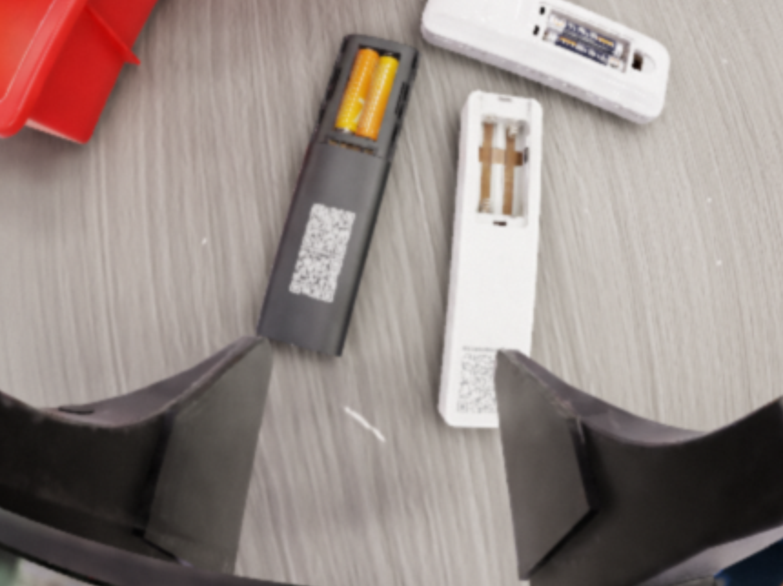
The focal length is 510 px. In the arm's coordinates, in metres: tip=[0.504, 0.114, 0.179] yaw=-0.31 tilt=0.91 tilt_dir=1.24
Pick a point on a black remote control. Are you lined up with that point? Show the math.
Black remote control: pixel (299, 282)
Where the gripper would land if it went straight down: (379, 326)
Gap right in the picture ≈ -0.036 m
Gap up in the picture ≈ 0.017 m
Picture right, in the arm's axes = (cos(yaw), sin(yaw)) = (cos(-0.31), sin(-0.31)) = (0.952, -0.305)
Picture up, in the arm's axes = (-sin(yaw), cos(yaw)) = (0.305, 0.952)
Move = gap right × picture right + gap up × picture up = -0.036 × (0.952, -0.305) + 0.017 × (0.305, 0.952) = (-0.029, 0.027) m
New position = tip + move = (0.504, 0.114) + (-0.029, 0.027) = (0.475, 0.141) m
Length of the move = √((-0.029)² + 0.027²) = 0.040 m
Lined up (within 0.02 m)? 0.040 ≥ 0.02, so no
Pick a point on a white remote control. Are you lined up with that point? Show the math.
White remote control: pixel (512, 210)
Where the gripper would land if it went straight down: (379, 326)
Gap right in the picture ≈ 0.058 m
Gap up in the picture ≈ 0.054 m
Picture right, in the arm's axes = (cos(yaw), sin(yaw)) = (cos(-0.31), sin(-0.31)) = (0.952, -0.305)
Picture up, in the arm's axes = (-sin(yaw), cos(yaw)) = (0.305, 0.952)
Move = gap right × picture right + gap up × picture up = 0.058 × (0.952, -0.305) + 0.054 × (0.305, 0.952) = (0.072, 0.034) m
New position = tip + move = (0.504, 0.114) + (0.072, 0.034) = (0.576, 0.148) m
Length of the move = √(0.072² + 0.034²) = 0.080 m
Lined up (within 0.02 m)? 0.080 ≥ 0.02, so no
